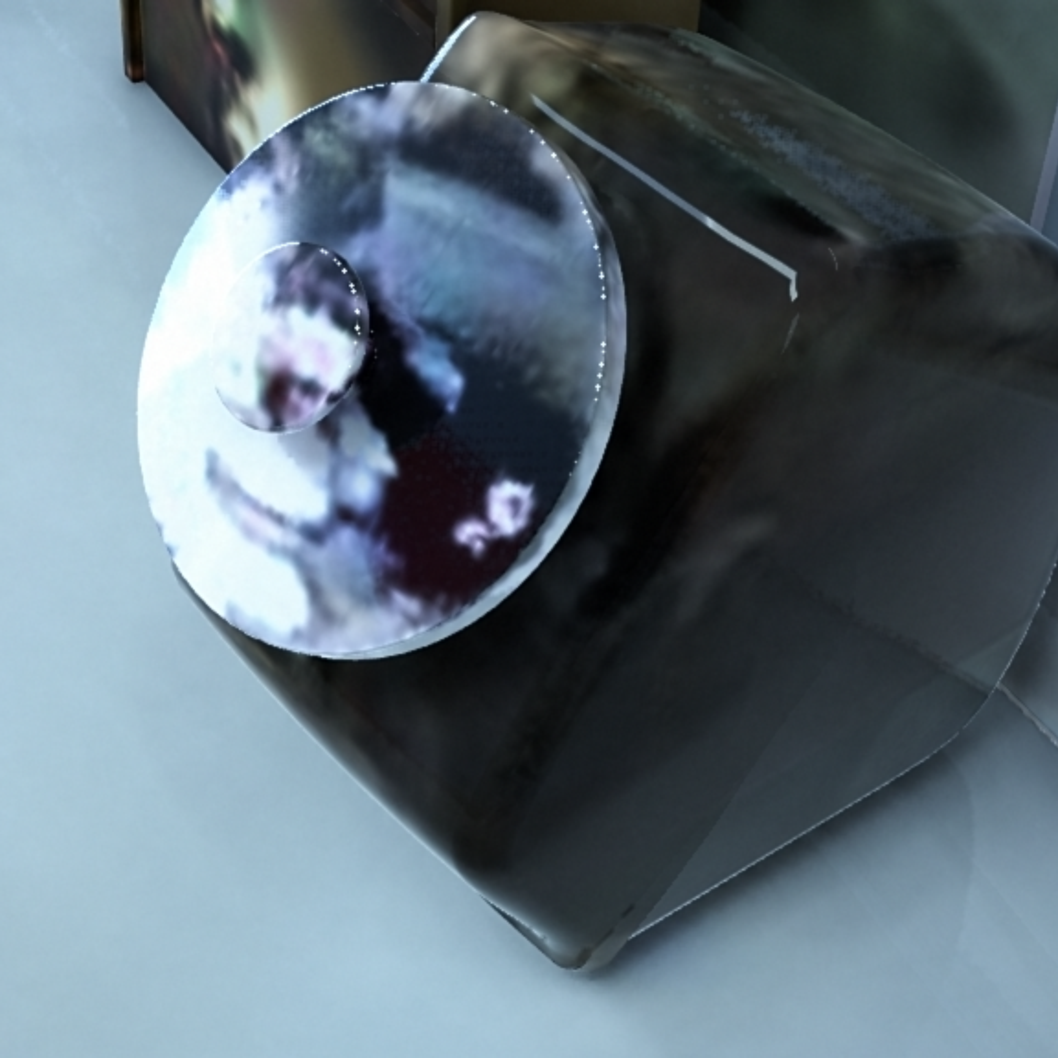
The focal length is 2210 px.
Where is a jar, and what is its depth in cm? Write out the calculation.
Location: (640, 292)
Edges: (325, 750), (885, 132)
Apparent size = sqrt((885 - 325)^2 + (750 - 132)^2) = 834 px
Actual size ≈ 19.1 cm
Distance = focal length * actual size / apparent size = 2210 * 19.1 / 834 = 50.6 cm
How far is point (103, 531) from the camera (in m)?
0.66
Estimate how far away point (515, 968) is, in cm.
54.3
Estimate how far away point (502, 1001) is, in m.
0.54
